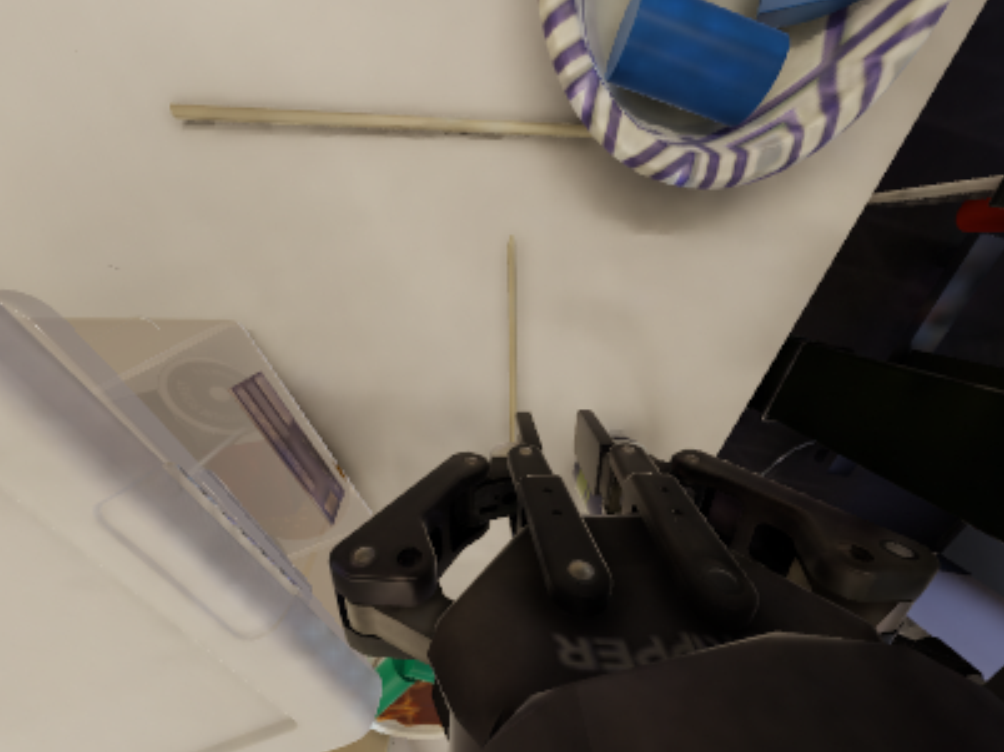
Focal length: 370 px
The true length of the blue cylinder near x=698, y=36, not its pixel size, is 0.06 metres.
Between the blue cylinder near x=698, y=36 and the wooden skewer near x=288, y=116, the one that lies farther from the camera is the wooden skewer.
